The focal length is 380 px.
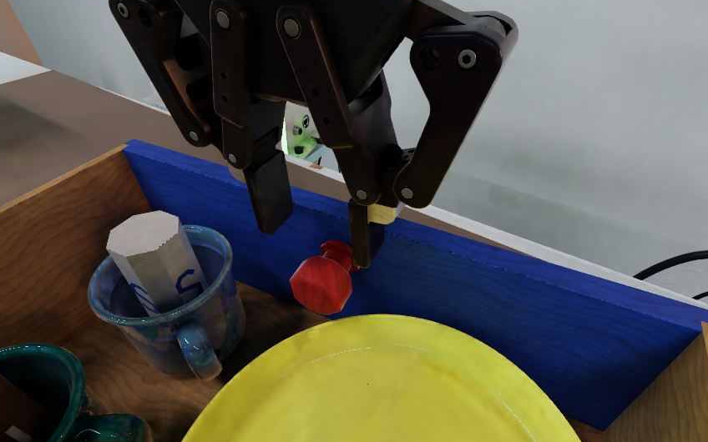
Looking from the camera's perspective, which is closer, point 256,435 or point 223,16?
point 223,16

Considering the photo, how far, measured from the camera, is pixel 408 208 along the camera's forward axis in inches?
15.03

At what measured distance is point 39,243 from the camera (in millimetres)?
244

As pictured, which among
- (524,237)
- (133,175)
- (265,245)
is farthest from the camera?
(524,237)

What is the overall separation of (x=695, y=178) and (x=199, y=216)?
927 mm

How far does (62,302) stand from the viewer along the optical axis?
0.27m

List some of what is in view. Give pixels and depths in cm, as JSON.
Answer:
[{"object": "knob", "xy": [322, 285], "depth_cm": 19.5}, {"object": "salt shaker", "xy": [159, 240], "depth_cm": 20.7}]

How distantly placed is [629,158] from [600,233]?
0.694ft

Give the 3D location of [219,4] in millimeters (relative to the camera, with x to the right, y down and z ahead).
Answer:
(-38, -63, 113)

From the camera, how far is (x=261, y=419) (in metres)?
0.20

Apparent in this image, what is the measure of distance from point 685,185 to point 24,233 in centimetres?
102.2

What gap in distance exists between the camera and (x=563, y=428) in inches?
6.68

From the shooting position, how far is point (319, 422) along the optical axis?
193 millimetres

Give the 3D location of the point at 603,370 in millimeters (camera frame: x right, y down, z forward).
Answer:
(126, 76, 184)

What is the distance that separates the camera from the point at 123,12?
138 millimetres

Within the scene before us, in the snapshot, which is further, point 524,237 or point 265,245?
point 524,237

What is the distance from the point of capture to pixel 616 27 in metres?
0.68

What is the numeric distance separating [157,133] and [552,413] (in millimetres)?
537
